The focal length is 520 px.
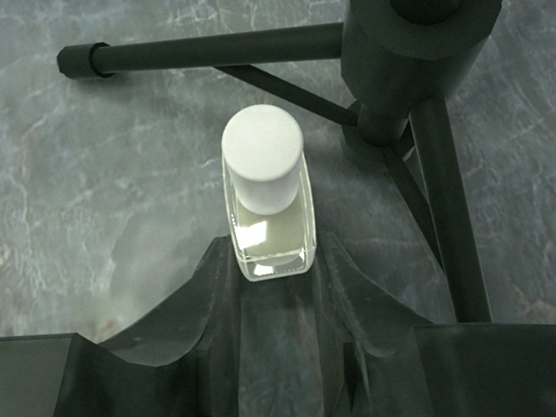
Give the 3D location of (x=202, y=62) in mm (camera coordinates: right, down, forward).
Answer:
(-20, -38, 138)

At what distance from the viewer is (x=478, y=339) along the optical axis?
0.03 m

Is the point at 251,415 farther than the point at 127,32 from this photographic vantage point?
No

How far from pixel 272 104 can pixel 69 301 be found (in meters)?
0.09

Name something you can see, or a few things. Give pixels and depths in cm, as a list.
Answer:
- white nail polish cap (276,147): 9.8 cm
- black tripod stand (426,47): 9.3 cm

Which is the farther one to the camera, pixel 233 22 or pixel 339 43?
pixel 233 22

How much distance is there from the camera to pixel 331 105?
14.6 centimetres

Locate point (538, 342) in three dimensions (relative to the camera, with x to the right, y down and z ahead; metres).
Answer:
(0.017, 0.009, 0.033)

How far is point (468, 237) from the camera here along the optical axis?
11.2cm

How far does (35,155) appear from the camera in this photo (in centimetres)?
17.0

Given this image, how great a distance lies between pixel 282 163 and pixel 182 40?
0.06m

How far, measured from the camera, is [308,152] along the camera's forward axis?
16.7 cm

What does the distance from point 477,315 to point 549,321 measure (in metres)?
0.05

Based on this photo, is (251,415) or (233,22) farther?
(233,22)

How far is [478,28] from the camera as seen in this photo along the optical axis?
93mm

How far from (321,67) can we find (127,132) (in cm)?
6.8

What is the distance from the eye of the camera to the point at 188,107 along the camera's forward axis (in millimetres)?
173

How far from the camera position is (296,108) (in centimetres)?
17.2
